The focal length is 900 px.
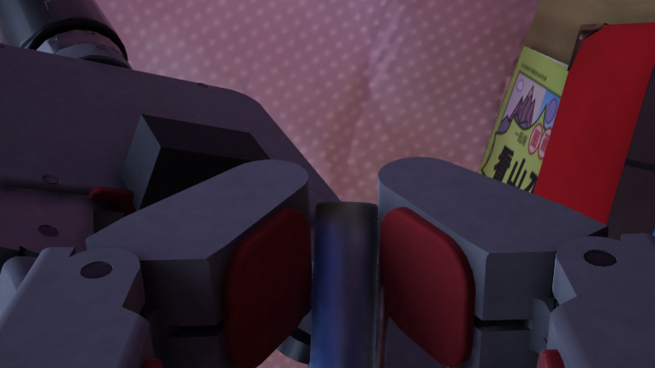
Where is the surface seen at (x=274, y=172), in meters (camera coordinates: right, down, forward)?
(-0.012, -0.003, 0.205)

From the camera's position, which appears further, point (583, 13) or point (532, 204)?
point (583, 13)

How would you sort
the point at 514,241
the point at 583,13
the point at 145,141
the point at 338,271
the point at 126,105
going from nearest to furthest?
the point at 514,241
the point at 338,271
the point at 145,141
the point at 126,105
the point at 583,13

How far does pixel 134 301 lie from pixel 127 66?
24.2 cm

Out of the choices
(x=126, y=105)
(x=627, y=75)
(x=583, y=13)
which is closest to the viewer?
(x=126, y=105)

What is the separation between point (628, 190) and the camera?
1.425ft

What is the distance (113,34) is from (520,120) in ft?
0.98

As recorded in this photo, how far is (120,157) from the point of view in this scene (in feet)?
1.01

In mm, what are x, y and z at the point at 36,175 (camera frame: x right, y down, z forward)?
(-89, -3, 276)

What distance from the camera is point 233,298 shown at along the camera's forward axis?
0.18 metres

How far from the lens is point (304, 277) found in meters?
0.20

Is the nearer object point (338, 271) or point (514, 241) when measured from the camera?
point (514, 241)

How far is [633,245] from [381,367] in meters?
0.07

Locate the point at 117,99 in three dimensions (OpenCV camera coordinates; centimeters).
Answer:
(-8.2, -3.3, 35.2)

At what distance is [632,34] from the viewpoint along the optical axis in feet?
1.57

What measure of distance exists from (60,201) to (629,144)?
29.9cm

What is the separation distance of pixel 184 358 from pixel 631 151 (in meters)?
0.32

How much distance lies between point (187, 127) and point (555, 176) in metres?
0.29

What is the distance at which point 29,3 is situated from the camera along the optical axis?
0.42 metres

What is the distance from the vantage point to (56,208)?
0.876ft

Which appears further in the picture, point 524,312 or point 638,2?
point 638,2

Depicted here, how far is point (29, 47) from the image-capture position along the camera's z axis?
0.40 metres

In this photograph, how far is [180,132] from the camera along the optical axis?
0.943 ft
